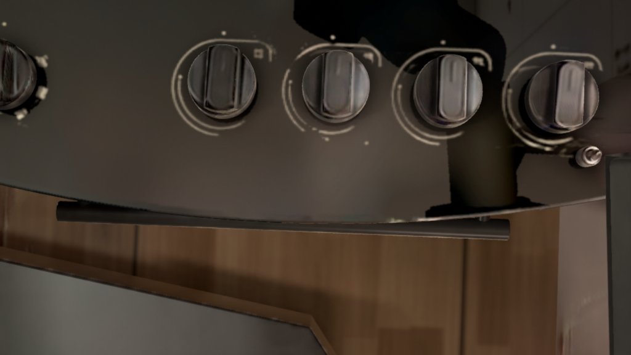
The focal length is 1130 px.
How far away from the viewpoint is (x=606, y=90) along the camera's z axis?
68.6 centimetres

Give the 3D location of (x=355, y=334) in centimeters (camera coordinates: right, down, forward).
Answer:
(5.4, 21.3, 153.1)

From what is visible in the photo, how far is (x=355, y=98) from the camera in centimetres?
66.4

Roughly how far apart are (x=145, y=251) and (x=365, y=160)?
0.902 meters

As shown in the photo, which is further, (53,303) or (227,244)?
(227,244)

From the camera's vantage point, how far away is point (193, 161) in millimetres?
683

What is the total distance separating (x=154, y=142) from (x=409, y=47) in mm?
165

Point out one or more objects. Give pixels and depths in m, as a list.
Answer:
- stove knob (336,95): 0.653 m

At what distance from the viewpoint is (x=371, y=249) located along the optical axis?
153.7 cm

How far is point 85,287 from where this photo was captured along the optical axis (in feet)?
4.238

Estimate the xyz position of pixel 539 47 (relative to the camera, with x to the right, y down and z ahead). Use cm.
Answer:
(13.7, -7.9, 68.7)

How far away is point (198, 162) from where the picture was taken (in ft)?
2.241

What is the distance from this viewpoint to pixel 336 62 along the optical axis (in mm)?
654

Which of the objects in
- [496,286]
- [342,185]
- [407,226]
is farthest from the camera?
[496,286]

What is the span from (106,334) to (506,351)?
0.556m

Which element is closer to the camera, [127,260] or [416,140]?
[416,140]

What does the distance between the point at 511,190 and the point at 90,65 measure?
26.7 cm

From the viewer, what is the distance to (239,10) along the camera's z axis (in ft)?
2.258
